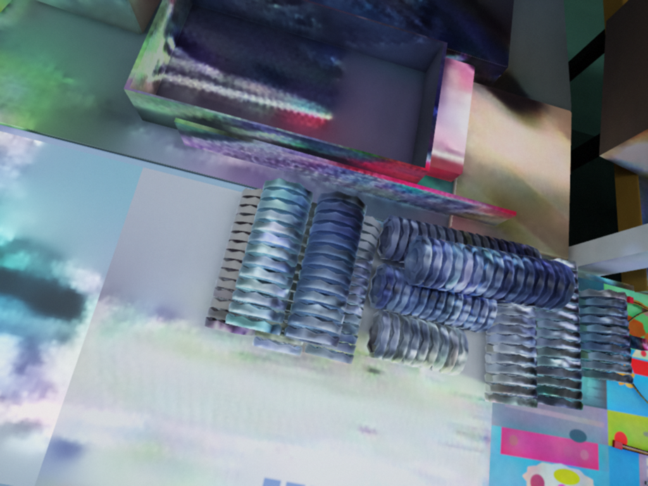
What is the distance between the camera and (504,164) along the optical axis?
0.584 meters

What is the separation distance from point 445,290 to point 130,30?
1.962 ft

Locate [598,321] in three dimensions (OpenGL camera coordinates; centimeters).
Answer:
(37.3, -10.7, -48.5)

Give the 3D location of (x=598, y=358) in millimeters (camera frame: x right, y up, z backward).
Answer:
(364, -153, -473)

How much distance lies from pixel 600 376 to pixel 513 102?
1.459 ft

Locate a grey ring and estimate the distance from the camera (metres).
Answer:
[590, 373], 0.476 metres

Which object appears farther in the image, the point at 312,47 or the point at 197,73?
the point at 312,47

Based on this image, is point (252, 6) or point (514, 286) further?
point (252, 6)

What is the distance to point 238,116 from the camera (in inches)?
21.14

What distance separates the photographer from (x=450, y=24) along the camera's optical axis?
59.4cm

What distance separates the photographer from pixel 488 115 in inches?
23.76

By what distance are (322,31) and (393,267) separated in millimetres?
397

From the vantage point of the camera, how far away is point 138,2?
0.520m

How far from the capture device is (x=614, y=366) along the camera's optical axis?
46.3 centimetres

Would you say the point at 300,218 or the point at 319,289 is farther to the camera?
the point at 300,218

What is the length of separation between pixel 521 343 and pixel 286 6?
1.907 ft

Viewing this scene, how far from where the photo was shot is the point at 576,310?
47.3 centimetres

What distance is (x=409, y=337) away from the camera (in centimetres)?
44.5
